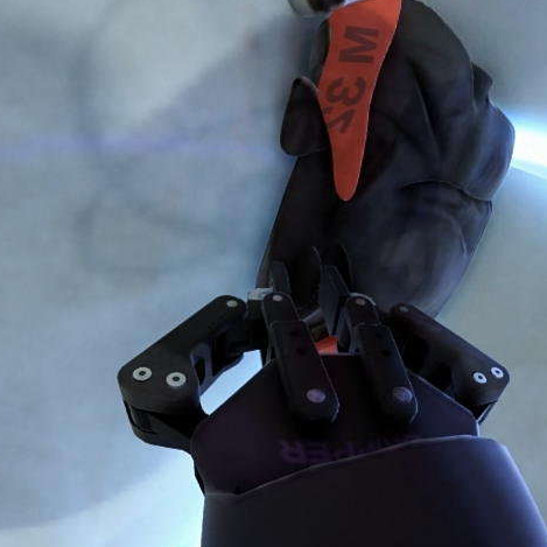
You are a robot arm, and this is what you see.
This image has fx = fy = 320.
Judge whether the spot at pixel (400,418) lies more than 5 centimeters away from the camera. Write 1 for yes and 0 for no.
1
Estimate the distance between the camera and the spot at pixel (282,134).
15.4 centimeters
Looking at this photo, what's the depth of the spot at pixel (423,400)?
8.2 centimeters
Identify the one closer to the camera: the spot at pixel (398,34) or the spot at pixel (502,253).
The spot at pixel (398,34)
